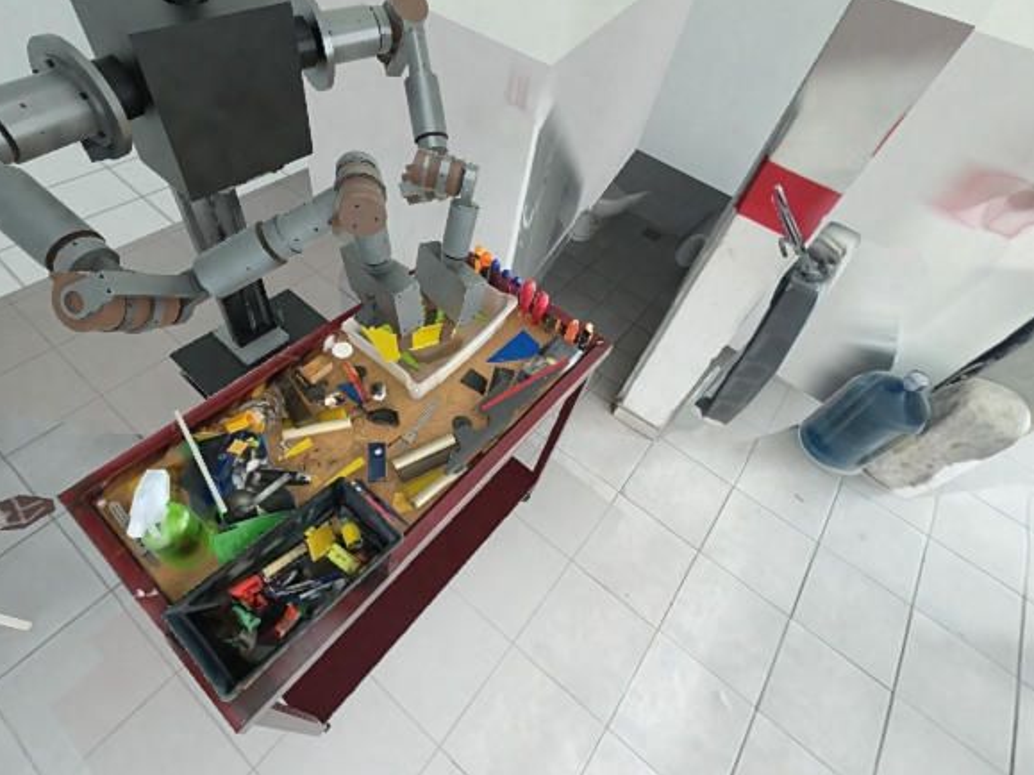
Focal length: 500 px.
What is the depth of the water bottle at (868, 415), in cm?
189.0
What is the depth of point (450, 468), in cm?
95.5
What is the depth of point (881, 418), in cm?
186.6
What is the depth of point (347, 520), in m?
0.84
